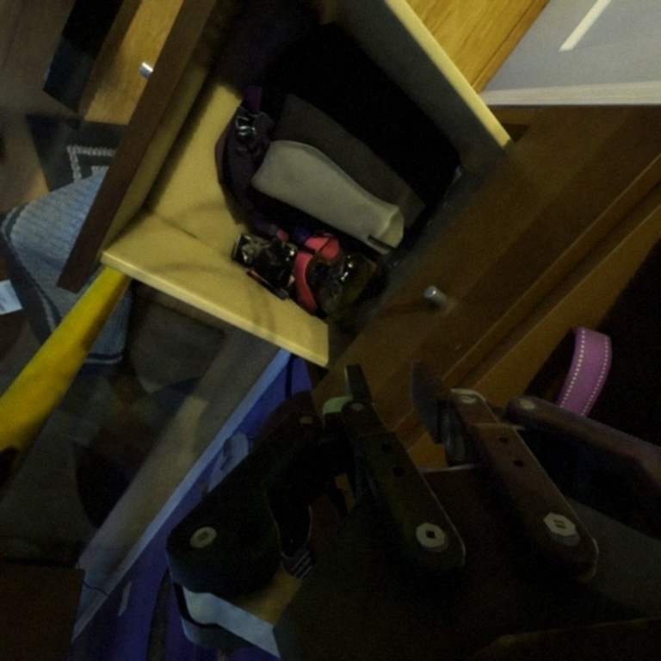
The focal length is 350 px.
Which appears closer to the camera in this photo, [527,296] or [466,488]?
[466,488]

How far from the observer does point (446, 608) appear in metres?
0.061

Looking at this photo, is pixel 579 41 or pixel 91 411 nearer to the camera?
pixel 579 41

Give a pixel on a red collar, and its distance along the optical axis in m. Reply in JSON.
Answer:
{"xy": [330, 250], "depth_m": 0.442}

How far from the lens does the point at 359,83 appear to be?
0.361 metres

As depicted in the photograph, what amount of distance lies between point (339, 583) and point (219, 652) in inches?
42.21

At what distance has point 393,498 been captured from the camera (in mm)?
76

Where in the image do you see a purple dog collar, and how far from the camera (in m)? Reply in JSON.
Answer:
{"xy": [596, 360], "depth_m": 0.238}

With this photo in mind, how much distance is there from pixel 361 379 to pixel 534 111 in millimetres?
340

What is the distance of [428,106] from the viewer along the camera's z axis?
0.363 meters

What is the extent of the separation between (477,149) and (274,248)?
255mm

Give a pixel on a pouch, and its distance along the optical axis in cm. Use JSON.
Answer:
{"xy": [360, 155], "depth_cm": 38.8}

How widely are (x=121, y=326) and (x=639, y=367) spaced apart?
4.493 feet

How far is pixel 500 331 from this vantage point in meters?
0.250

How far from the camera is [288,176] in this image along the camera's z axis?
0.380 metres

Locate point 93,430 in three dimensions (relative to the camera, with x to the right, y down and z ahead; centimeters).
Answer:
(-102.2, 43.2, 151.4)

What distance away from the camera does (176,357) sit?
142.1cm

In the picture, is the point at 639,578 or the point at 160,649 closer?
the point at 639,578

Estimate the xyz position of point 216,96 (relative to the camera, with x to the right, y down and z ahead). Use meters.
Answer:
(-0.125, -0.256, 0.385)

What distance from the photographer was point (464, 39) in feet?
3.576
